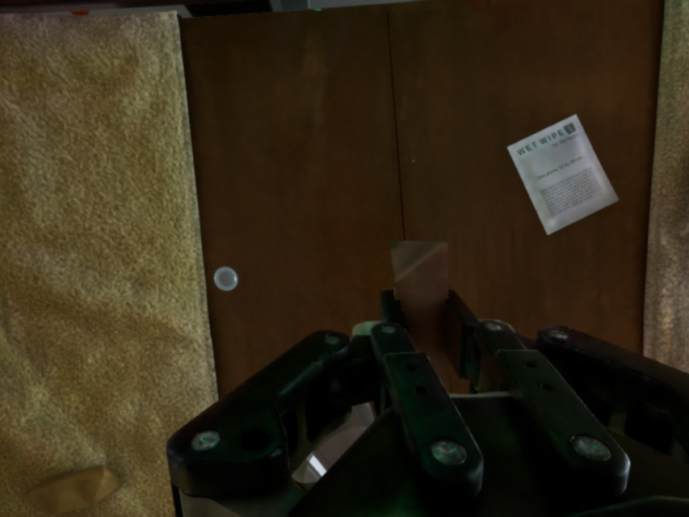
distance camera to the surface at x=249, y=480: 7.2cm.
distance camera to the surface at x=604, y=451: 6.5cm.
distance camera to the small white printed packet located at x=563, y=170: 30.6cm.
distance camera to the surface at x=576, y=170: 30.6cm.
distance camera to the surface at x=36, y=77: 30.3cm.
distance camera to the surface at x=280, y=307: 32.0cm.
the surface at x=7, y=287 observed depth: 31.5cm.
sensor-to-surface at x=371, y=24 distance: 30.5cm.
